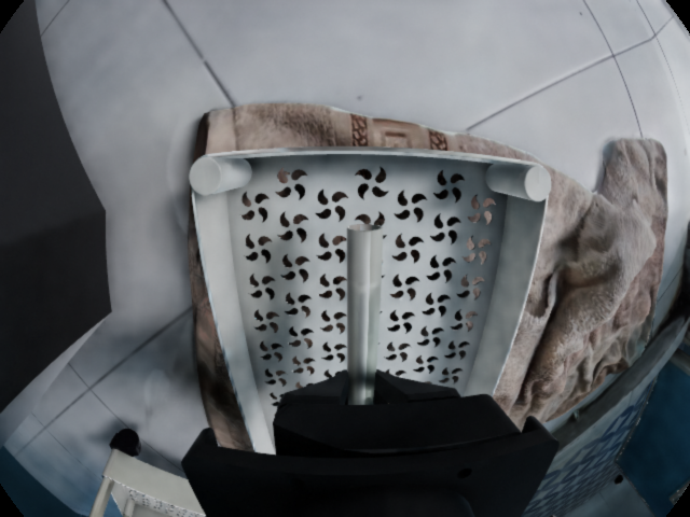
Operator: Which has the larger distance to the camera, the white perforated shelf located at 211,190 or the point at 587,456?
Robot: the point at 587,456
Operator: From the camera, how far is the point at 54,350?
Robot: about 4.4 inches
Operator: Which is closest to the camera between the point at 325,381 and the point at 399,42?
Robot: the point at 325,381
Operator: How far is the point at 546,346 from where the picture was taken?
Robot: about 8.2 inches
